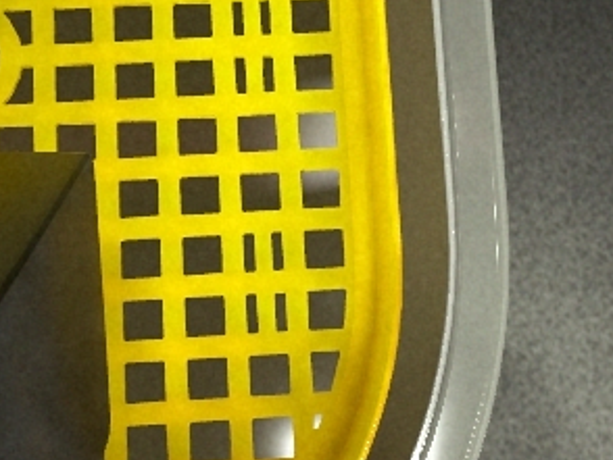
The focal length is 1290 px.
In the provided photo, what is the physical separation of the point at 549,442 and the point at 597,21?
3.28 inches

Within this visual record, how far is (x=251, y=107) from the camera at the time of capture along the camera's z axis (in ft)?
0.762

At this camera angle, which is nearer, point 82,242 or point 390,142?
point 82,242

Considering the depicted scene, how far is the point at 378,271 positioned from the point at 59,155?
146 mm

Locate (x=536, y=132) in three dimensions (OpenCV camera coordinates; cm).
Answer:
(4.5, -1.9, 25.2)

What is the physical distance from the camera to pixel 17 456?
0.066 m

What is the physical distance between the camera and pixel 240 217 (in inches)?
9.04

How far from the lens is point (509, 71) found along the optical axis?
25.4 cm

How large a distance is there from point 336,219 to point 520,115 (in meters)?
0.048

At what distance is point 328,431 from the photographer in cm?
22.5

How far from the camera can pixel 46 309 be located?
0.071 meters

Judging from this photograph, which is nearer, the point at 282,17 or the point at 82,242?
the point at 82,242

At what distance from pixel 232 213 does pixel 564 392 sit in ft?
0.239

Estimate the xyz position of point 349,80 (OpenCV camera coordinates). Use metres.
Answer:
(0.008, -0.027, 0.233)

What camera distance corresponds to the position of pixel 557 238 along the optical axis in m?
0.250

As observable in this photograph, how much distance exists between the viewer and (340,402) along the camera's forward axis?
0.226 metres

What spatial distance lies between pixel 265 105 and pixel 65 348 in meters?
0.159

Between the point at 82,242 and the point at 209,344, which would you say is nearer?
the point at 82,242

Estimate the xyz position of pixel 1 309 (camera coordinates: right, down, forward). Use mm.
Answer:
(-15, 4, 62)

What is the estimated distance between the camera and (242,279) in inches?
8.99
